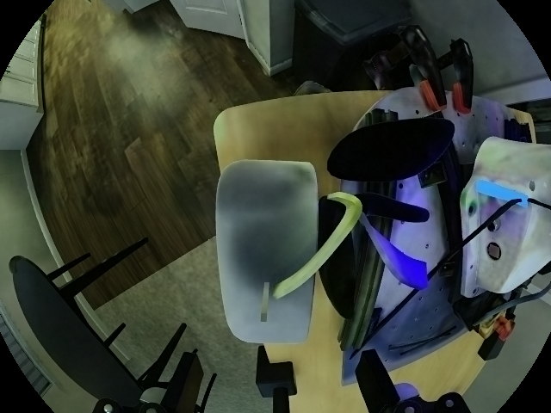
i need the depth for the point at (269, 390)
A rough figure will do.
I'd say 0.21 metres.
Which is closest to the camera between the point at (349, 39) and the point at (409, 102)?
Looks like the point at (409, 102).
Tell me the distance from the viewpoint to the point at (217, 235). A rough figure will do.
The camera is 0.13 metres from the point at (217, 235).
